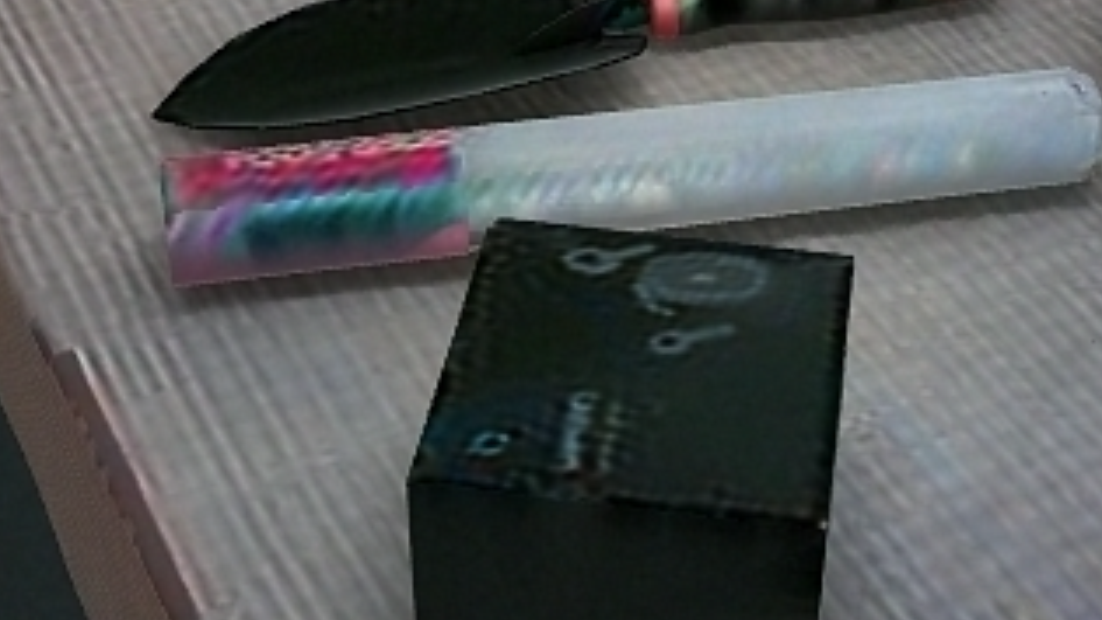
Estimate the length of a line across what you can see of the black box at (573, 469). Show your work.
Physical size ~ 10.3 cm
Edges: (416, 452), (832, 497)
Size in pixels = sqrt((832 - 416)**2 + (497 - 452)**2) = 418 px
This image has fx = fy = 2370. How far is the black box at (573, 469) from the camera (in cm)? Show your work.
Depth = focal length * physical size / size in pixels = 2370 * 10.3 / 418 = 58.4 cm
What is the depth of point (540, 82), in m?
0.83
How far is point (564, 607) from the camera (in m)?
0.60
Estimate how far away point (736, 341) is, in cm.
62.7
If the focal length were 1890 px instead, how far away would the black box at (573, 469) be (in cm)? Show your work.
Depth = focal length * physical size / size in pixels = 1890 * 10.3 / 418 = 46.6 cm
